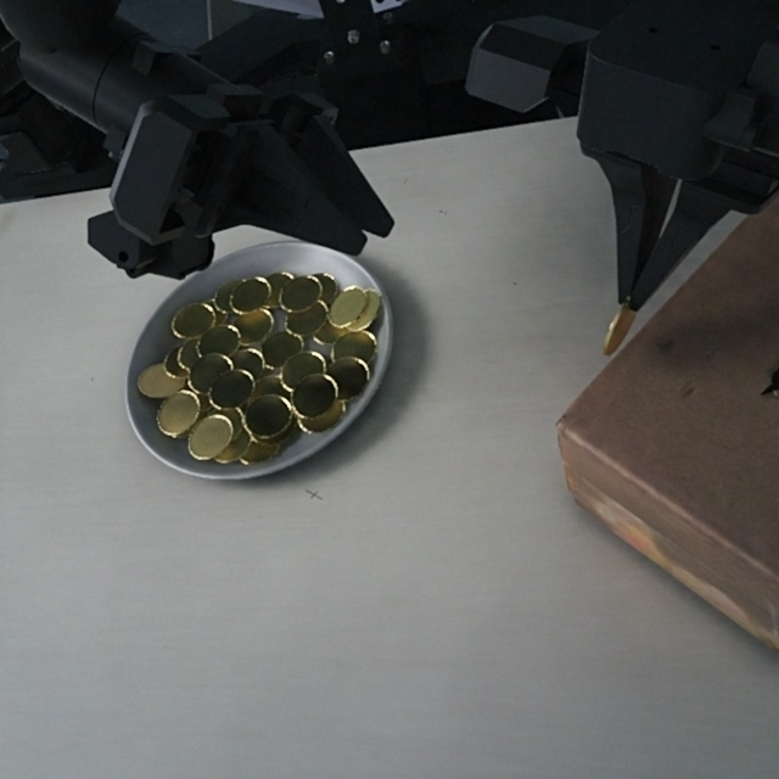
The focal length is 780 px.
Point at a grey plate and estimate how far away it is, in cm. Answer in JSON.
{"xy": [242, 259], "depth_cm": 61.0}
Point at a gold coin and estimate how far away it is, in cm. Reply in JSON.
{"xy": [611, 345], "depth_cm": 36.0}
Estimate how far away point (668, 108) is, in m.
0.234
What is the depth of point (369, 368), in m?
0.541
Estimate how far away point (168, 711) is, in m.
0.453
